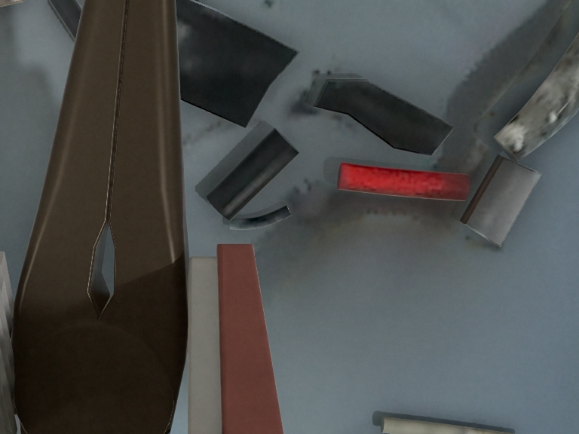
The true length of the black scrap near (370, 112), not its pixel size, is 22 mm.
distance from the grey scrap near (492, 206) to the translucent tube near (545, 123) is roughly 16 mm
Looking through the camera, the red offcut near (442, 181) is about 147 mm away.
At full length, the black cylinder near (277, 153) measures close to 16 mm.
